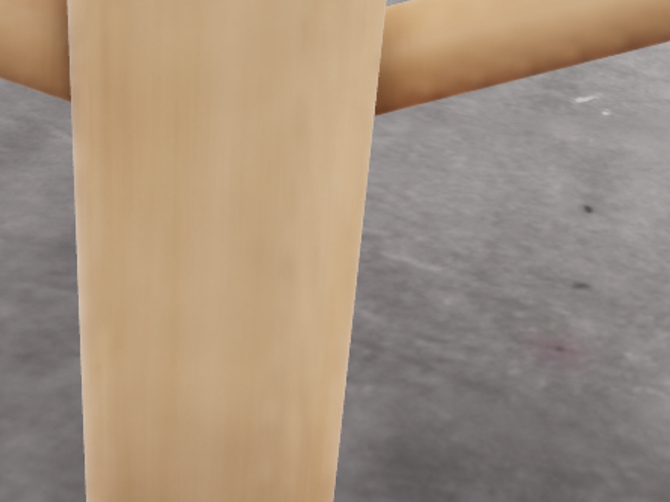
> how far apart the surface at (537, 452) and the surface at (315, 437)
In cm, please. Tell me briefly.
Just about 18.4 centimeters.
> the depth at the surface at (315, 437)? In cm, please. Tell me briefly.
Approximately 9.9 centimeters.
> Compare the depth of the surface at (595, 52) and the surface at (483, 428). Which is farther? Answer in a sentence.
The surface at (483, 428), it's more distant.
> Camera-to-surface at (537, 452) range? In cm, please. Tell me briefly.
27.3 centimeters from the camera.
